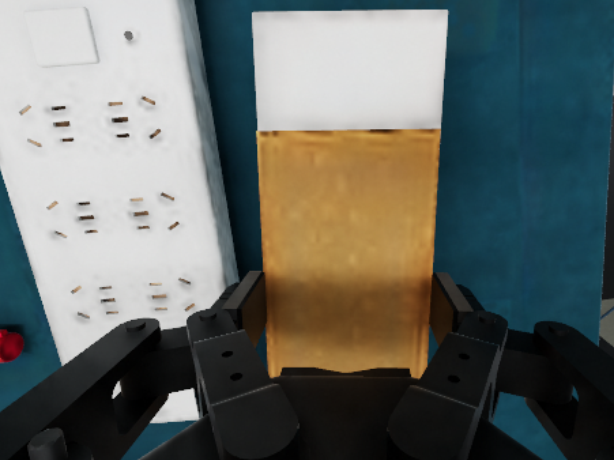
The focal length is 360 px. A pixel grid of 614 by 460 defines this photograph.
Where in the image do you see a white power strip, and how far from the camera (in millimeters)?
(128, 132), 168 millimeters

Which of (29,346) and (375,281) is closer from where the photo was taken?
(375,281)

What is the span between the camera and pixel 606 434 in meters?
0.070

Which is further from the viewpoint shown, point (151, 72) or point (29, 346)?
point (29, 346)

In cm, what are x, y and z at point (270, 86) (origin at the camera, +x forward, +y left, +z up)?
(13.3, 1.1, 5.2)

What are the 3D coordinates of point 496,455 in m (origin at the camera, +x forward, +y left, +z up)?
(0.060, -0.034, -0.039)

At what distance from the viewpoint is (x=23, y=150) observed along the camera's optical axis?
176mm

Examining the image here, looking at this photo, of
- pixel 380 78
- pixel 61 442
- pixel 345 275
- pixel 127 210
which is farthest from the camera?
pixel 127 210

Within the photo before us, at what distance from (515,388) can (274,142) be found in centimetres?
11.2

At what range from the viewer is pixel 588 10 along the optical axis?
156 mm

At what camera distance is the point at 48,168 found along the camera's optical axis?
17.7cm

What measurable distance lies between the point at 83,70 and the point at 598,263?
0.273 m

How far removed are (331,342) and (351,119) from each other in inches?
3.62

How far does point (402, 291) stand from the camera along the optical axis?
0.145 metres

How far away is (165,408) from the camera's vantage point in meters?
0.207

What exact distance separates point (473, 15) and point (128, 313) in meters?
0.222

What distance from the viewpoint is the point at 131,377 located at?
10.8cm

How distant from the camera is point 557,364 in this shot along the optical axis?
8.6 cm
